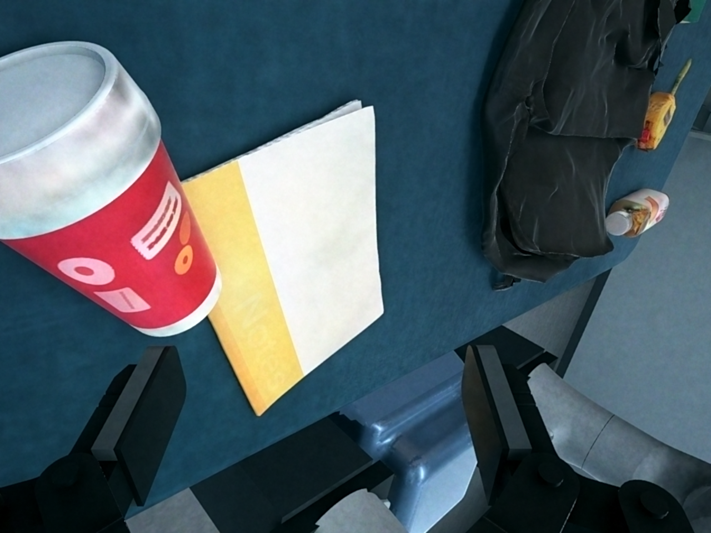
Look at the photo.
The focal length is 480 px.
The camera's distance to the black backpack near (584, 86) comes out to 20 in.
The z-distance from the camera to the juice bottle near (645, 210) is 32 in.
Relative to the camera, the spot at pixel (22, 223) sits at a depth of 6 in.
Going straight from the spot at pixel (125, 467) to the juice bottle near (645, 210) covers 35 in.
The distance separating the black backpack near (584, 86) and the spot at pixel (657, 140) is roughly 13 in.
